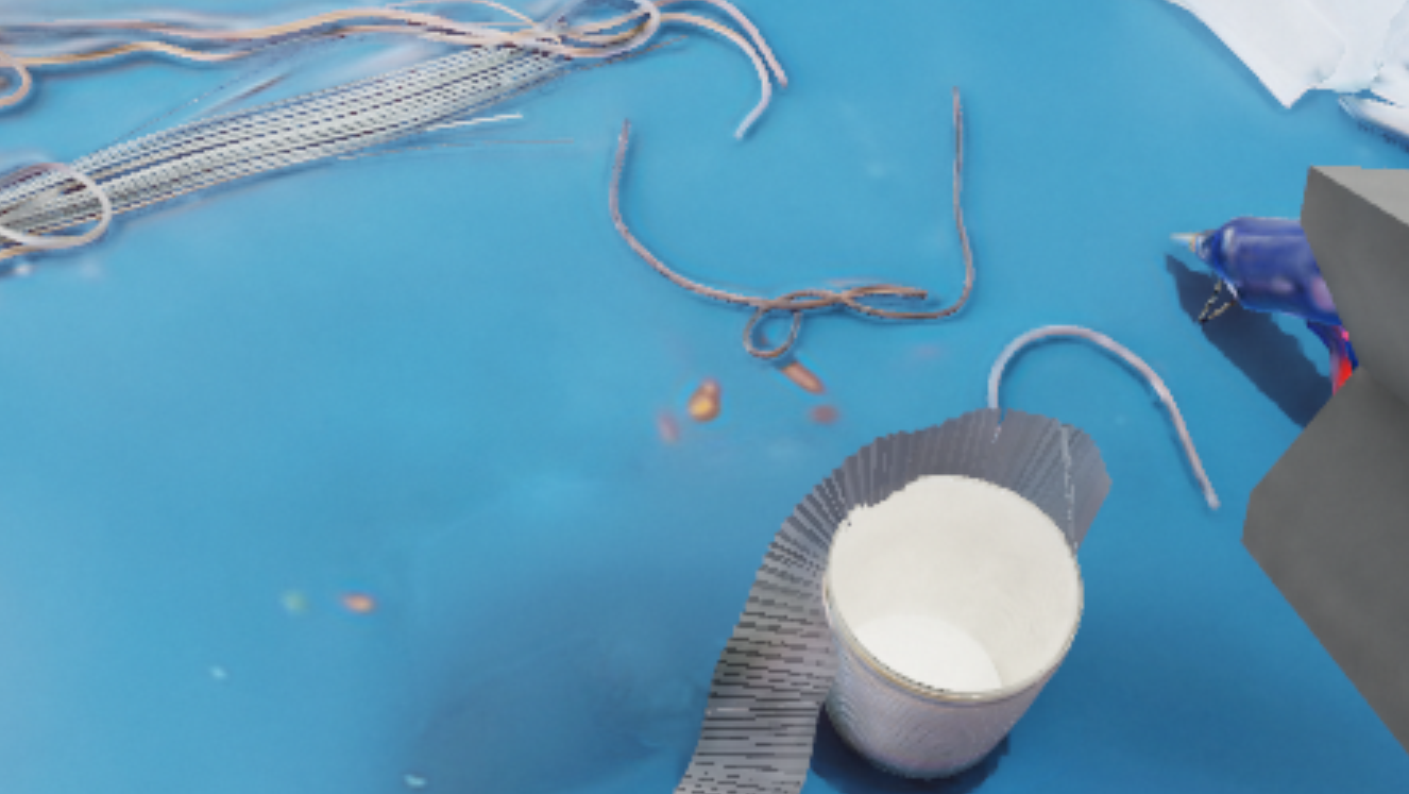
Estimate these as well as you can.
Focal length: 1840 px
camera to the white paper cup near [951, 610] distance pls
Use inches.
23.1 inches

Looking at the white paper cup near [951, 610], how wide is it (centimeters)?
7.0 centimeters

